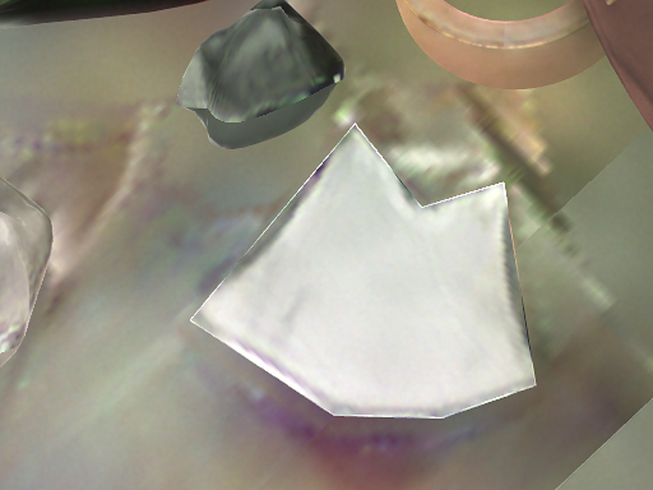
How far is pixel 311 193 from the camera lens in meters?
1.010

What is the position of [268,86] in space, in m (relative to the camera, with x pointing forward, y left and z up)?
(0.999, 0.022, 0.061)

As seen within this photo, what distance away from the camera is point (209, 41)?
1.015 meters

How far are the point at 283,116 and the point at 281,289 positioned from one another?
0.217 feet

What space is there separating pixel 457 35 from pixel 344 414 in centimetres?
14.9

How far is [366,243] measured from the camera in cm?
100.1

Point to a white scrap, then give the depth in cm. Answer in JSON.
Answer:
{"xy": [385, 304], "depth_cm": 99.3}

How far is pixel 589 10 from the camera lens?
96.0cm

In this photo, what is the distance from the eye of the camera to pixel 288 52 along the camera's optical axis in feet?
3.285

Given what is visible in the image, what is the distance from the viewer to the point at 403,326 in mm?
989

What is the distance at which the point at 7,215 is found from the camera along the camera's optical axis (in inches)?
39.47

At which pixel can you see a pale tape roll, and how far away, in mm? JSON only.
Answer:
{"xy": [515, 44], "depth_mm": 969}

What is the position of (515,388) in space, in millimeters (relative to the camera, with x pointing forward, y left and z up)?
(976, -71, -54)

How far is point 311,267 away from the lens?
3.285 ft

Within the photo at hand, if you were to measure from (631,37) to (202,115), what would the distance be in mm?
170
